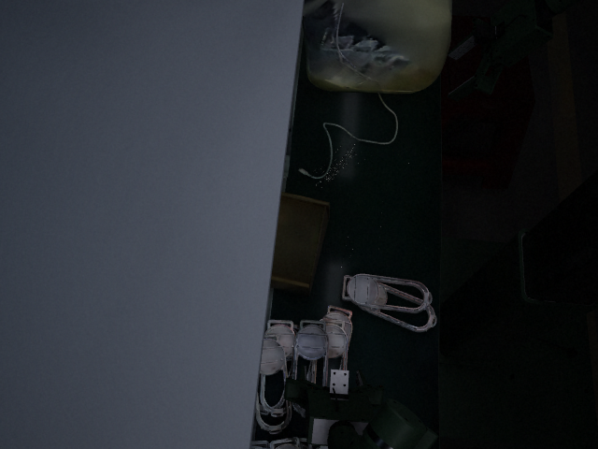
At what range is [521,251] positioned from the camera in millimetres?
1113

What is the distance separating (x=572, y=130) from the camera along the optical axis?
2.264m

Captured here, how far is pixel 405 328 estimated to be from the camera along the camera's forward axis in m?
1.165

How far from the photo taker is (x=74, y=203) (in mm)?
658

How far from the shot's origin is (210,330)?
614mm

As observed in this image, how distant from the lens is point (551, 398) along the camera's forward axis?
61.06 inches

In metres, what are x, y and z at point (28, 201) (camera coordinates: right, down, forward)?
(-0.296, -0.025, 0.656)

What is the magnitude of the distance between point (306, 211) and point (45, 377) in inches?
26.86

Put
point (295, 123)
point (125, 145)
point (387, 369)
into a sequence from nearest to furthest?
point (125, 145) → point (387, 369) → point (295, 123)

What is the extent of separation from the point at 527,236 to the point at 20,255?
0.855 metres

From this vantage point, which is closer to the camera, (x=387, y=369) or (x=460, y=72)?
(x=387, y=369)

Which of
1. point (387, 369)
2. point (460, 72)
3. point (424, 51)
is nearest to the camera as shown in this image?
point (387, 369)

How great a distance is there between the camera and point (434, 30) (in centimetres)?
119.3

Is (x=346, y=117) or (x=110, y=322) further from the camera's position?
(x=346, y=117)

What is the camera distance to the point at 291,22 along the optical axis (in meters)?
0.772

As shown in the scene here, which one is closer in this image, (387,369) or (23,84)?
(23,84)

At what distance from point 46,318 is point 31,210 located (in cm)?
12.3

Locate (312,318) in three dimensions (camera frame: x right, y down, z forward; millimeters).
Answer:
(26, 182, 1161)

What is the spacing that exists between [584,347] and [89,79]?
1.441 m

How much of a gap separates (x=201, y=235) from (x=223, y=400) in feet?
0.579

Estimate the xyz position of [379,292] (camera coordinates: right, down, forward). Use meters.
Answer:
(0.159, 0.134, 1.184)

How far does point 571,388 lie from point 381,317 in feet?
2.376

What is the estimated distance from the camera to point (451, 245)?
1699 mm
